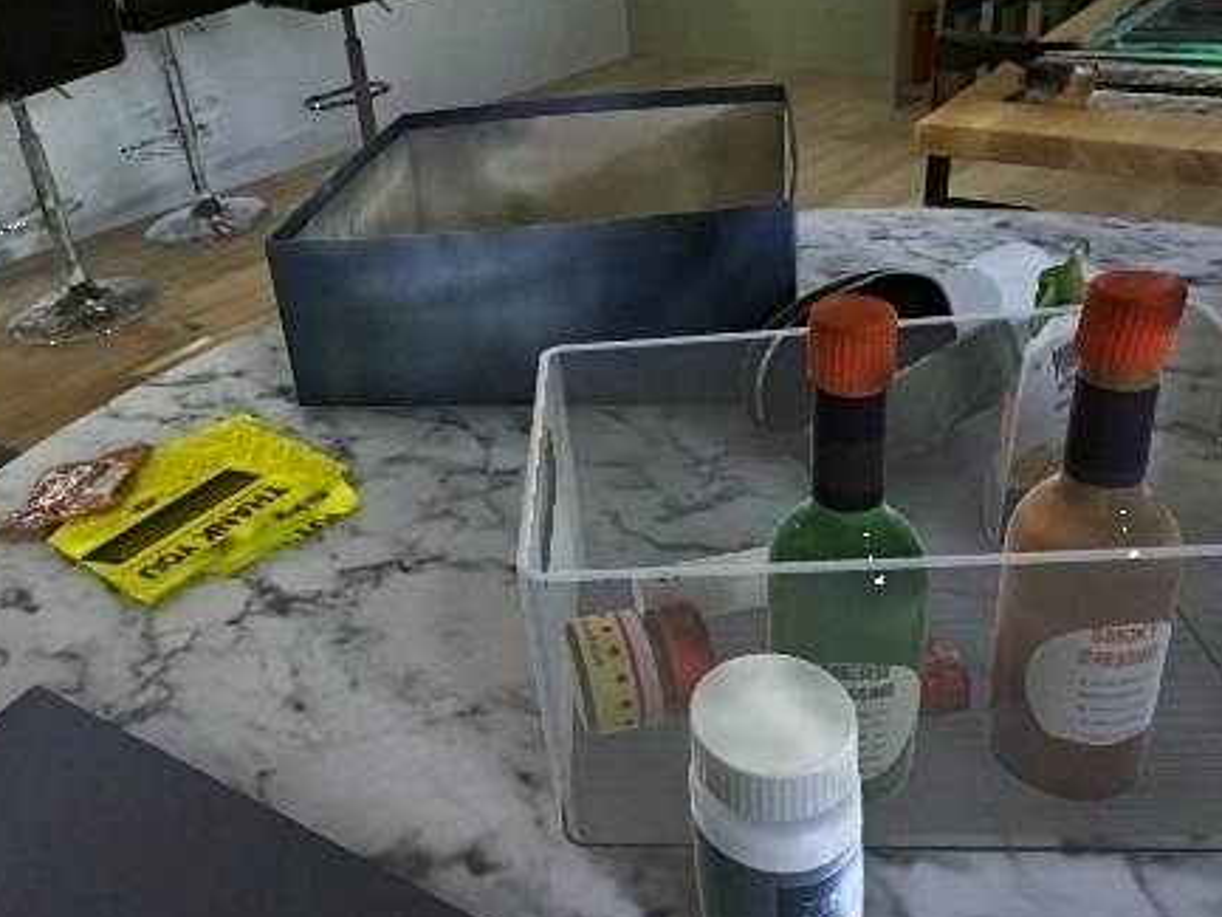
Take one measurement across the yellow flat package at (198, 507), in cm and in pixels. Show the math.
Physical size ≈ 14.3 cm
Endpoints: (84, 564), (313, 450)
Size in pixels = √((313 − 84)² + (564 − 450)²) = 256 px
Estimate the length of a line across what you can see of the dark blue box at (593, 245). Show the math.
Physical size ≈ 30.8 cm
Endpoints: (271, 279), (798, 224)
Size in pixels = √((798 − 271)² + (279 − 224)²) = 530 px
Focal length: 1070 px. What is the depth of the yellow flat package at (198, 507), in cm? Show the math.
Distance = focal length × physical size / size in pixels = 1070 × 14.3 / 256 = 59.8 cm
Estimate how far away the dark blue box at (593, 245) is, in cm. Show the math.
Distance = focal length × physical size / size in pixels = 1070 × 30.8 / 530 = 62.2 cm
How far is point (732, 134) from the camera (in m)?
0.819
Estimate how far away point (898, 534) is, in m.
0.335
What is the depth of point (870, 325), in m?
0.301
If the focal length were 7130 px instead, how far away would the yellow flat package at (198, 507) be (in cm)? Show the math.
Distance = focal length × physical size / size in pixels = 7130 × 14.3 / 256 = 398.3 cm
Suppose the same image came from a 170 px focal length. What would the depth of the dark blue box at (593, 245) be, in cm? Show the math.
Distance = focal length × physical size / size in pixels = 170 × 30.8 / 530 = 9.9 cm
